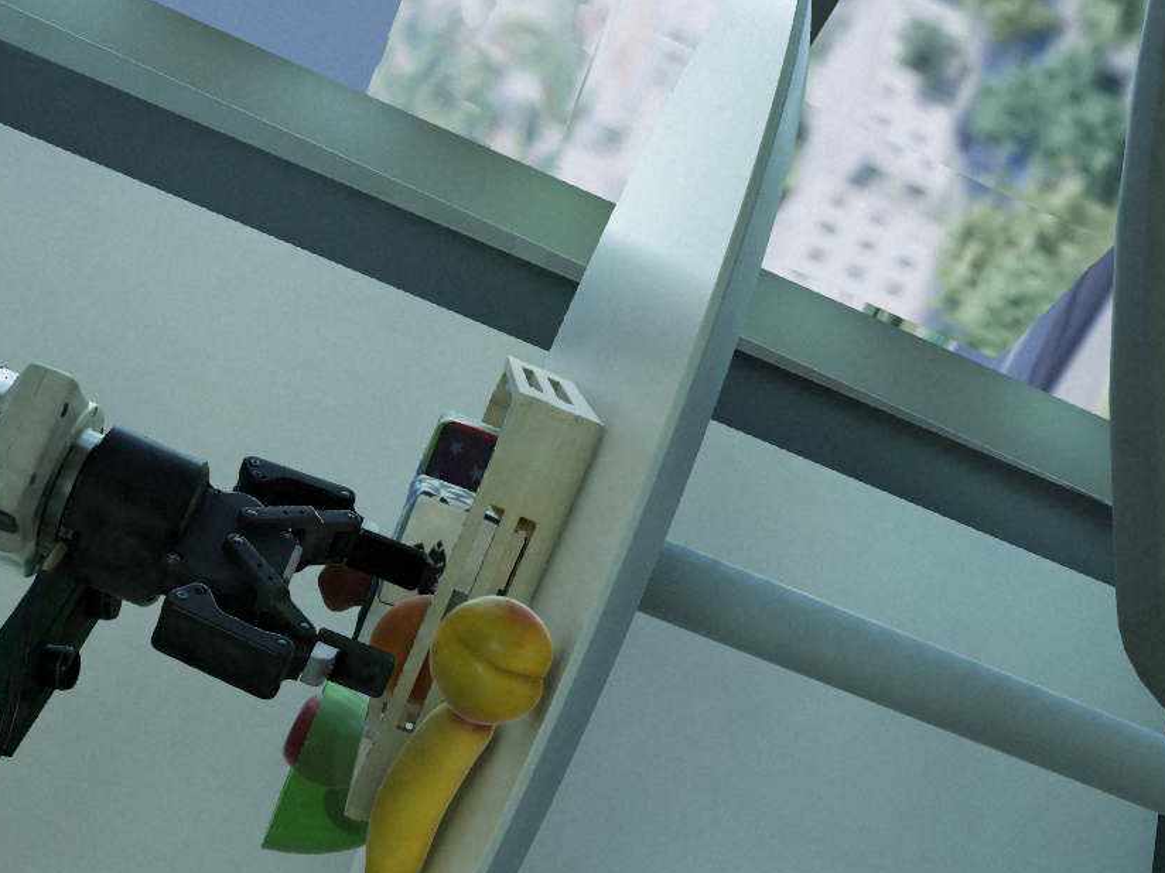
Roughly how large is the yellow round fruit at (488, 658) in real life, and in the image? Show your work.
Physical size ~ 6.1 cm
Endpoints: (469, 720), (508, 597)
Size in the image = sqrt((508 - 469)**2 + (720 - 597)**2) = 129 px
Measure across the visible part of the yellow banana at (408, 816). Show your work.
Physical size ~ 4.0 cm
Endpoints: (376, 799), (435, 831)
Size in the image = sqrt((435 - 376)**2 + (831 - 799)**2) = 67 px
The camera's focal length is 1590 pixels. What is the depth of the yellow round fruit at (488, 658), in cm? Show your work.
Depth = focal length * physical size / size in the image = 1590 * 6.1 / 129 = 75.2 cm
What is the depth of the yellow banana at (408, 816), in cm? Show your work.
Depth = focal length * physical size / size in the image = 1590 * 4.0 / 67 = 94.9 cm
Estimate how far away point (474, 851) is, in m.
0.785
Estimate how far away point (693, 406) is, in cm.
75.5
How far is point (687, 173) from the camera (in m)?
1.047
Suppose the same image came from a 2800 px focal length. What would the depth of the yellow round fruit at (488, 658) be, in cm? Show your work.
Depth = focal length * physical size / size in the image = 2800 * 6.1 / 129 = 132.4 cm
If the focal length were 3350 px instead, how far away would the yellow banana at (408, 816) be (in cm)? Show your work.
Depth = focal length * physical size / size in the image = 3350 * 4.0 / 67 = 200.0 cm
